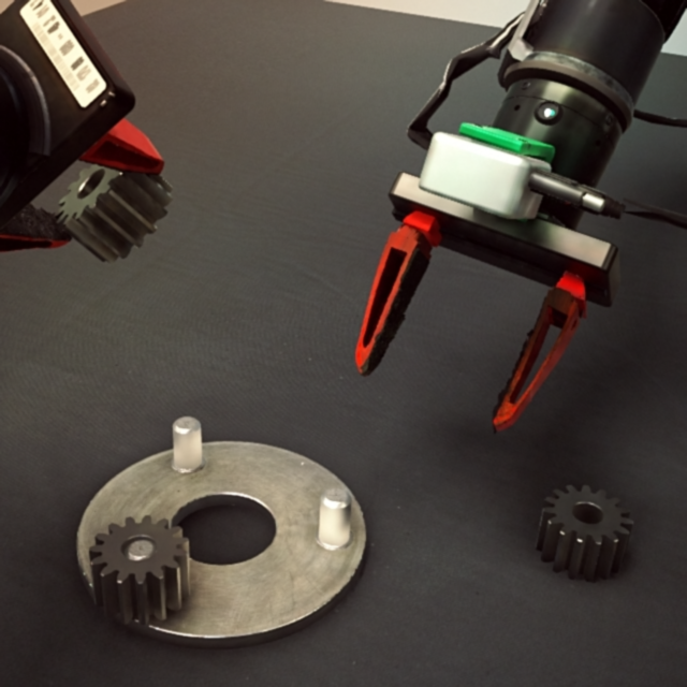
1. Where along the depth axis is the silver carrier plate at (x=316, y=537), counting from the camera (mm)?
489
2. Tell me the distance from the camera to pixel (x=274, y=89). (in mm)
1093
3. From the camera's point of view, is pixel (x=71, y=335) more than 1000 millimetres away? Answer yes or no.
No.
